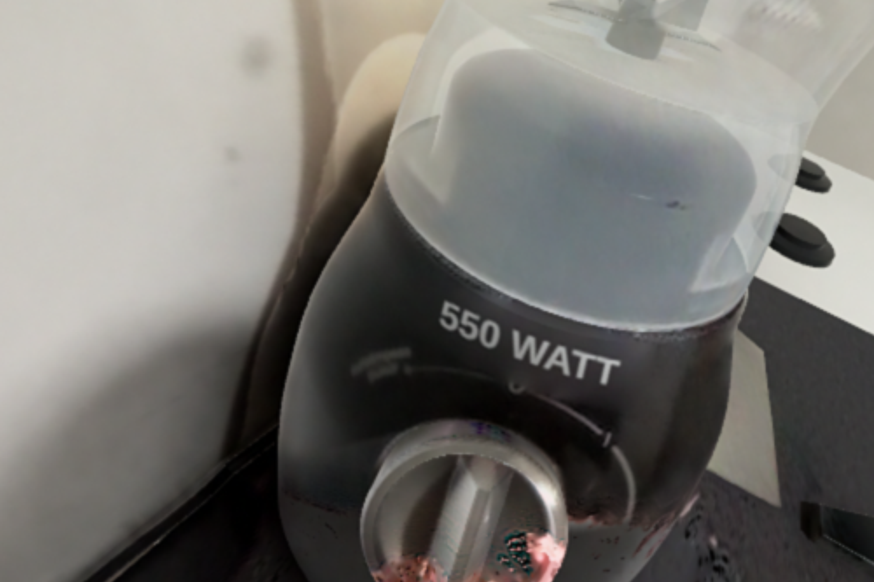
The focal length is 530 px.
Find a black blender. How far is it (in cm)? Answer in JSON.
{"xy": [472, 525], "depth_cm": 12.2}
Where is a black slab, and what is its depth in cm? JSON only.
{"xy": [855, 546], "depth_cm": 27.9}
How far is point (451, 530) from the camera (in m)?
0.126
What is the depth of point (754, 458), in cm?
31.5
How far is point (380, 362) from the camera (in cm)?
14.3
